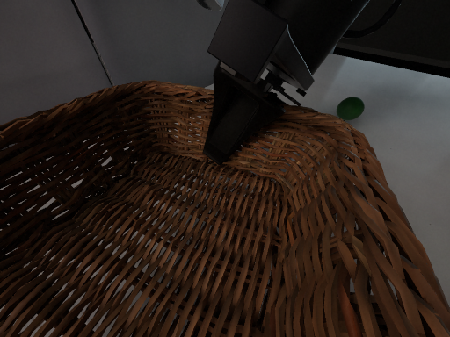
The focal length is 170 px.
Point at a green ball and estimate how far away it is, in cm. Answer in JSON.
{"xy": [353, 106], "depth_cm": 31.2}
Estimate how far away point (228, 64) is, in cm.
5.9
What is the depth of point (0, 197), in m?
0.092
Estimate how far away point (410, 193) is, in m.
0.229
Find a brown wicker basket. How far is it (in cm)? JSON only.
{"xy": [314, 310], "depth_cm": 5.8}
